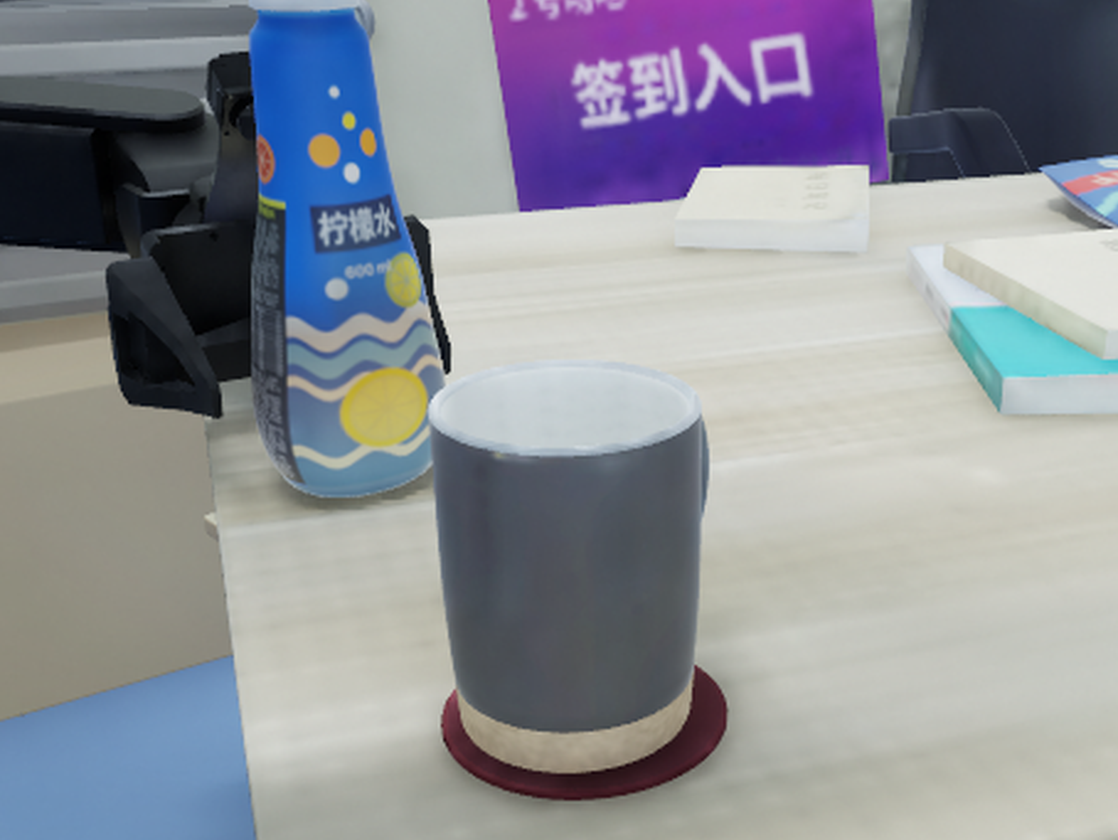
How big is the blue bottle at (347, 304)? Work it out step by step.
True size: about 19.2 cm
Endpoints: (345, 9), (349, 496)
Size in the image = sqrt((349 - 345)^2 + (496 - 9)^2) = 487 px
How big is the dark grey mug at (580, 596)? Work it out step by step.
True size: about 12.8 cm
Endpoints: (562, 359), (594, 770)
Size in the image = sqrt((594 - 562)^2 + (770 - 359)^2) = 412 px
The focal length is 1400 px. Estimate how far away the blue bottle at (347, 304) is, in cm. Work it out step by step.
Depth = focal length * true size / size in the image = 1400 * 19.2 / 487 = 55.2 cm
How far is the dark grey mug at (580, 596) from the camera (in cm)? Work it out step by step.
Depth = focal length * true size / size in the image = 1400 * 12.8 / 412 = 43.5 cm
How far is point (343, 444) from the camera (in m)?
0.580
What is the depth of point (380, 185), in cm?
55.8
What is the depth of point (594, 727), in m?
0.410
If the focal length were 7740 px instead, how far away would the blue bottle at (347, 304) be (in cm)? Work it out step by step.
Depth = focal length * true size / size in the image = 7740 * 19.2 / 487 = 305.1 cm
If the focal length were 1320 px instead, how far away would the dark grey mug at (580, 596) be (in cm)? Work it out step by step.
Depth = focal length * true size / size in the image = 1320 * 12.8 / 412 = 41.0 cm
